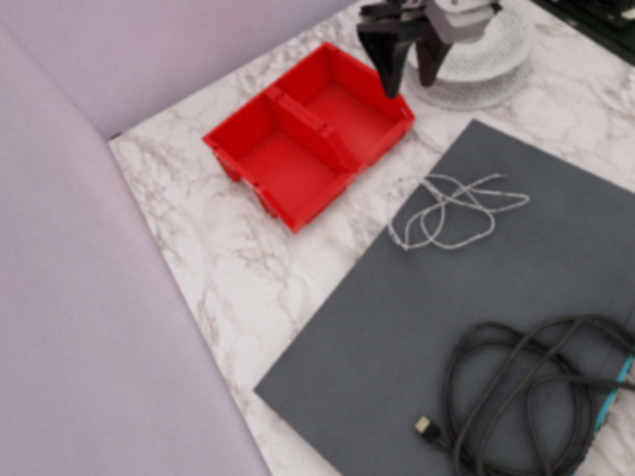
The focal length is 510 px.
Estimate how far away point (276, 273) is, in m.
0.67
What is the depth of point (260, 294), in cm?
65.6
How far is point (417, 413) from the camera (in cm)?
51.2
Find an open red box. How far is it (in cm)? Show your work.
Pixel: (327, 104)
Opposite edges: (268, 85), (354, 179)
Size in pixels = sqrt((354 - 268)**2 + (179 - 85)**2) = 127 px
True size ~ 18.9 cm
Depth = focal length * true size / size in pixels = 510 * 18.9 / 127 = 75.9 cm
